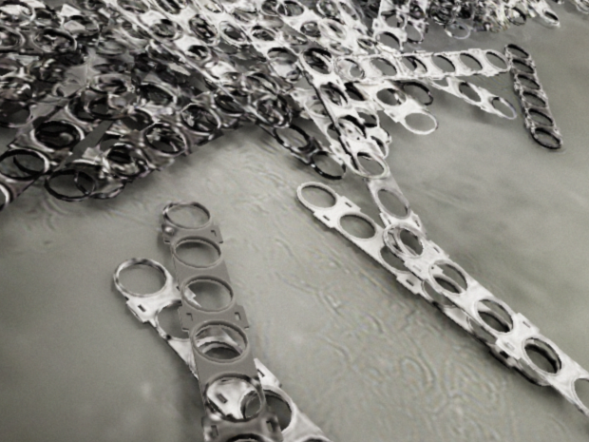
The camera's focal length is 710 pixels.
- What's the distance from my viewpoint to the strip at x=147, y=303?
- 211 mm
- What's the distance from my viewpoint to the spot at pixel x=447, y=128?
- 347 mm
- What's the distance from my viewpoint to the spot at pixel x=337, y=410?
- 205 mm
- What's the distance from my viewpoint to the spot at pixel x=245, y=93?
- 291 mm
